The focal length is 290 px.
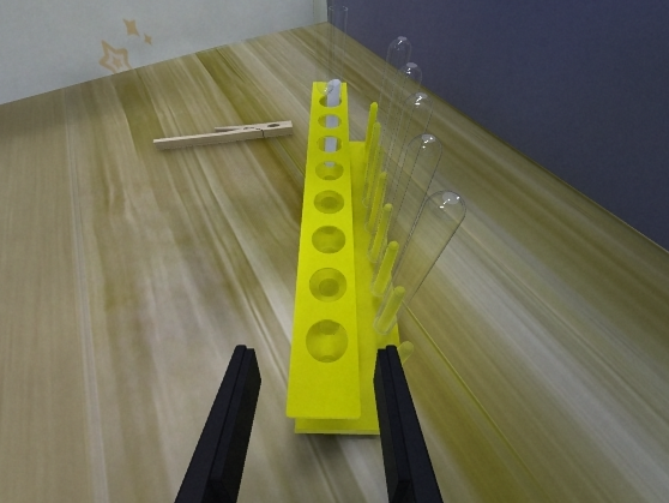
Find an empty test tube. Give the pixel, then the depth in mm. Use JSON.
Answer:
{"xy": [395, 234], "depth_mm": 169}

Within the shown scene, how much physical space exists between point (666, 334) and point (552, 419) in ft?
0.44

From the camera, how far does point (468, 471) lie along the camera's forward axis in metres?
0.20

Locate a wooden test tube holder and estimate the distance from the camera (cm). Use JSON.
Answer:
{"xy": [282, 127], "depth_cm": 36.9}

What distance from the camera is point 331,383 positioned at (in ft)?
0.46

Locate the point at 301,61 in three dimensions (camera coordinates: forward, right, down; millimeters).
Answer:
(488, -58, -332)

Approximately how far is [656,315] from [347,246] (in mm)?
285

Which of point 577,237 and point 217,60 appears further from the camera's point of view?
point 217,60

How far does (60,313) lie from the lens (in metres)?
0.25

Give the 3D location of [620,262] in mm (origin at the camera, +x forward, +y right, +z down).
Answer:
(284, 275, 9)

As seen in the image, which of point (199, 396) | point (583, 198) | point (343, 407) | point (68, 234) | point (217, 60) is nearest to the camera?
point (343, 407)

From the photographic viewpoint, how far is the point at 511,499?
19.1 centimetres

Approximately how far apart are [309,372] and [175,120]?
1.338 feet

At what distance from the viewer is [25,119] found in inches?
15.37

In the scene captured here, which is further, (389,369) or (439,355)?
(439,355)

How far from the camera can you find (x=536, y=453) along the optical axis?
0.20 m

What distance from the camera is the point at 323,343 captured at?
0.22 meters

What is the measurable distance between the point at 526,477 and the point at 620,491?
0.06m

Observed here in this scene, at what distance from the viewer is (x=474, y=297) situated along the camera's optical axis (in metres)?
0.26
